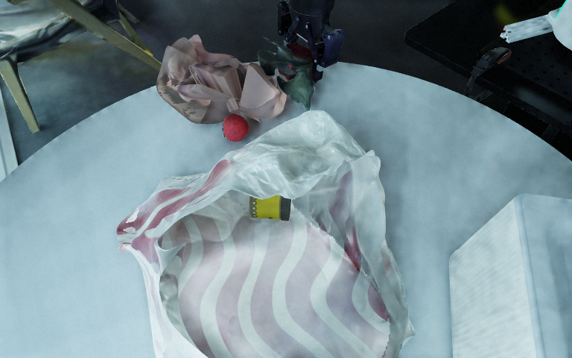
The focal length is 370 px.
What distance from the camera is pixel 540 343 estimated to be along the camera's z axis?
0.273m

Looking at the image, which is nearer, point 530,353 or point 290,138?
point 530,353

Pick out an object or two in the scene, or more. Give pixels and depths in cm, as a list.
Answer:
- small red ball [234,127]: 58.7 cm
- red green artificial plant [289,57]: 63.3 cm

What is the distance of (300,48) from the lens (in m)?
0.653

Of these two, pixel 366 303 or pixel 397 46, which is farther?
pixel 397 46

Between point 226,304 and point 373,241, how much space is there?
19.8cm

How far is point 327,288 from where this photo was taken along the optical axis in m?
0.467

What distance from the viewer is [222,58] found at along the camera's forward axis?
0.675 m

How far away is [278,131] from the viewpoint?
423 mm

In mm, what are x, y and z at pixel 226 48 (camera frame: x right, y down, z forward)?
(-324, -706, 1993)

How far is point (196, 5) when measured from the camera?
2255 millimetres

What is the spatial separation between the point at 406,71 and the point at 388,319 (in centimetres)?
161.2

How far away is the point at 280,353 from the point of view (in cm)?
42.5

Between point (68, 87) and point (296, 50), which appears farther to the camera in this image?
point (68, 87)

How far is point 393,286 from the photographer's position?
0.410m

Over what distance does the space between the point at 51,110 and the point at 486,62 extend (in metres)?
1.861

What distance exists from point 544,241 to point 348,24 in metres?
1.983

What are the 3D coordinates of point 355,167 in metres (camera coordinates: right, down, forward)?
(0.088, -0.015, 0.465)
